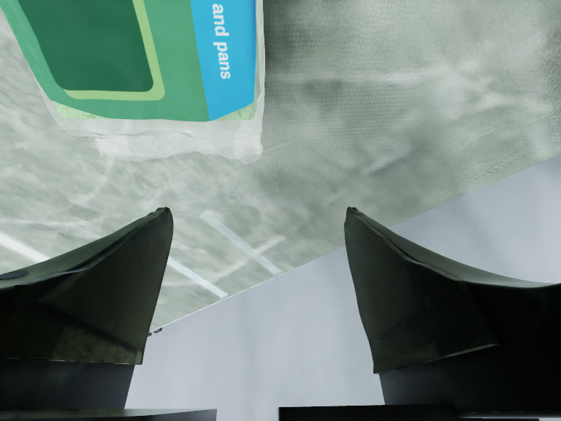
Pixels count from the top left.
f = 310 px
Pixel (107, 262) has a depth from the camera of nine centimetres.
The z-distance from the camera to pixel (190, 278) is twenty-eight centimetres.
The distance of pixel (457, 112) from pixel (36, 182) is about twenty-six centimetres.
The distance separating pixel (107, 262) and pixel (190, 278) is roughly twenty centimetres.
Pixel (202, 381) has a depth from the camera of thirty-two centimetres.
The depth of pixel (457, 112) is seventeen centimetres.
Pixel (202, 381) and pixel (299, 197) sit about twenty-three centimetres from each other.
